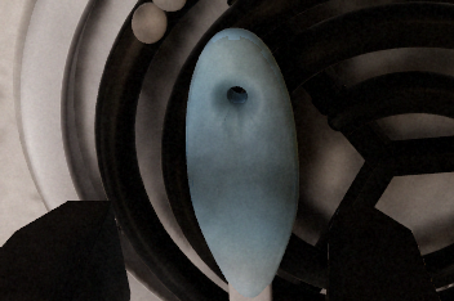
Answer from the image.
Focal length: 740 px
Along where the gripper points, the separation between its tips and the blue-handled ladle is 11 mm.
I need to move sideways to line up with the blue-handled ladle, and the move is 2 mm right.
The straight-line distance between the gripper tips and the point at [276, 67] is 31 mm.
